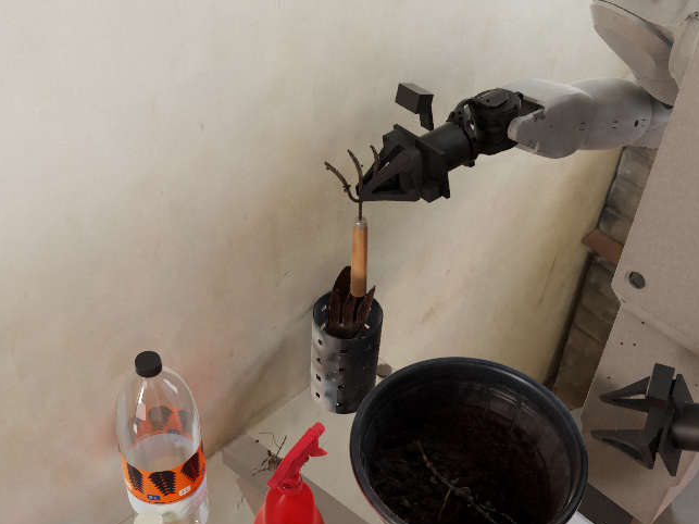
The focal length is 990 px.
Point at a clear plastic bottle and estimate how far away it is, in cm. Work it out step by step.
Location: (174, 460)
Edges: (121, 462), (203, 450)
Apparent size = √((203 - 121)² + (462 - 450)²) = 83 px
Actual size ≈ 9.9 cm
Depth = focal length · actual size / apparent size = 990 · 9.9 / 83 = 118.1 cm
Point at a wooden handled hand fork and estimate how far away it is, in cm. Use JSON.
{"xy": [358, 281], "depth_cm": 130.4}
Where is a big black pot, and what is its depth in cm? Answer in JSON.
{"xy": [532, 461], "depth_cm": 144.0}
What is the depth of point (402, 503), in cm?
138.0
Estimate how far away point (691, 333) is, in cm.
123.1
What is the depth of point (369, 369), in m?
1.484
